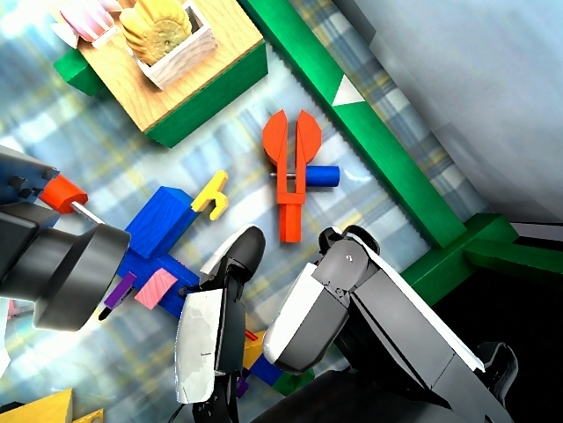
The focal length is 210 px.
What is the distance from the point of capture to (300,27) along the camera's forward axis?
0.609 ft

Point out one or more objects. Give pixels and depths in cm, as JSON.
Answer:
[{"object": "blue pin", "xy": [322, 174], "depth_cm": 18.2}, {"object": "round cookie", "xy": [157, 37], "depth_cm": 12.8}, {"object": "red toy", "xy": [303, 158], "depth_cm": 17.9}, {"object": "sweet", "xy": [83, 11], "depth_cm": 13.7}, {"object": "long blue beam", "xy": [149, 245], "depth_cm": 16.3}, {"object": "rig", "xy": [485, 243], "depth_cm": 16.6}]

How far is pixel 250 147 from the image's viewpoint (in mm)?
201

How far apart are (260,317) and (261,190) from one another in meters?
0.123

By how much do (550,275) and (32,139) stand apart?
0.412 meters

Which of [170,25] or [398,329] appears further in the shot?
[170,25]

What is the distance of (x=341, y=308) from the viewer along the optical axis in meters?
0.069

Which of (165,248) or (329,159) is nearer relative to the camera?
(165,248)

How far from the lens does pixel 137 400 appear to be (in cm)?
20.7

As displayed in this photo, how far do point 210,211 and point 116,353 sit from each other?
167mm

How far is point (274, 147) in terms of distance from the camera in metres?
0.178

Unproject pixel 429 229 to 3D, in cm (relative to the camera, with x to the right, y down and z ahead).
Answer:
(13.4, 1.6, 19.0)

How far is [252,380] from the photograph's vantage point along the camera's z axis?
206mm

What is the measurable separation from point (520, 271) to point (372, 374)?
13.6 centimetres

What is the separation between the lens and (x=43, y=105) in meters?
0.199

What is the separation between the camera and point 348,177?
20.1cm

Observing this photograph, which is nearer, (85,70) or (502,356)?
(502,356)

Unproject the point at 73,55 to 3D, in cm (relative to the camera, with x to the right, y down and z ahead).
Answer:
(-15.9, -11.9, 16.1)
